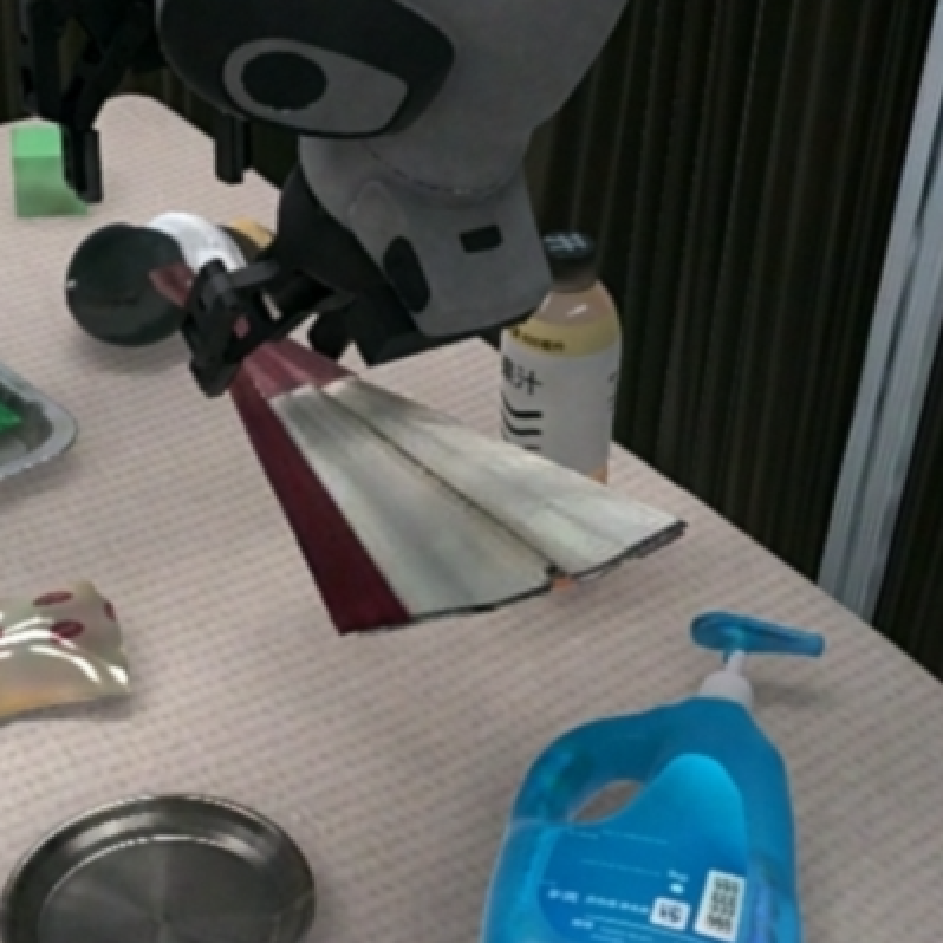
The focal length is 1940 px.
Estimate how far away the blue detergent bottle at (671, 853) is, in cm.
84.8
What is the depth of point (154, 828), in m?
0.935
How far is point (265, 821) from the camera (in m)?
0.924
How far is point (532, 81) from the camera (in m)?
0.752
